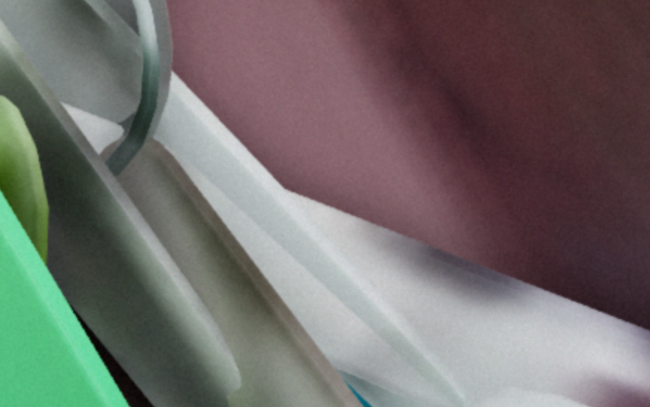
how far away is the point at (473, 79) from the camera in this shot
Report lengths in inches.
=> Roughly 6.1 inches.
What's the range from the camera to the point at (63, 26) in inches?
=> I'd estimate 5.5 inches.
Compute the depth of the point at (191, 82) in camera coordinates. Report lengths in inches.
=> Estimated at 6.2 inches.
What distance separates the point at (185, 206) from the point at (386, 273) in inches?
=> It comes to 0.8 inches.
